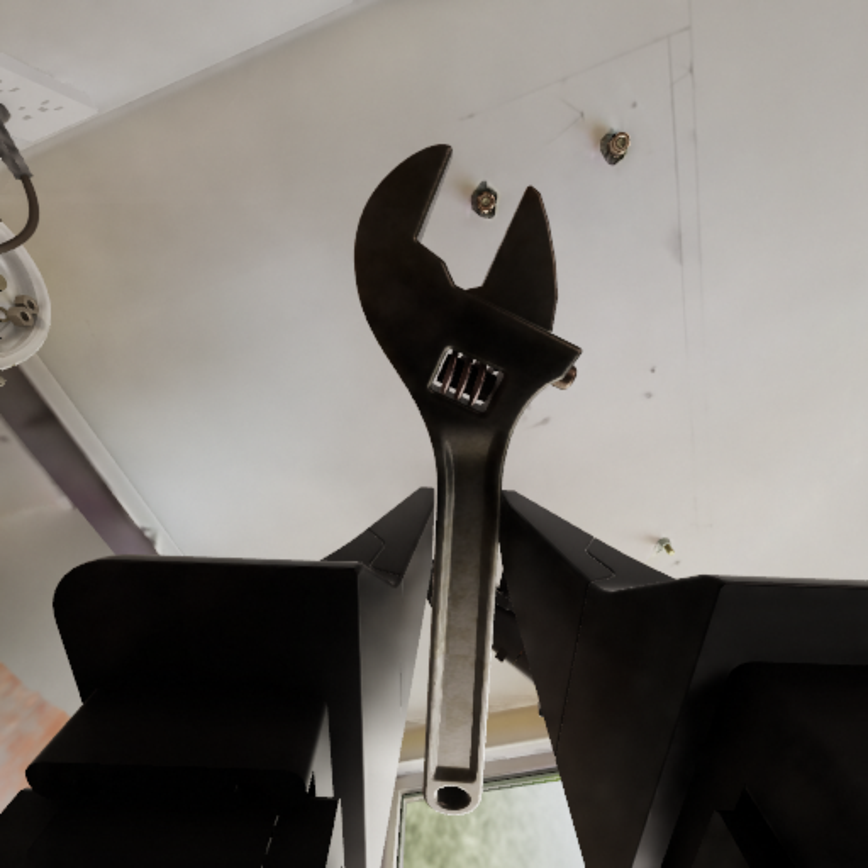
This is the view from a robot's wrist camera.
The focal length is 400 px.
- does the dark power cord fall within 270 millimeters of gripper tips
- no
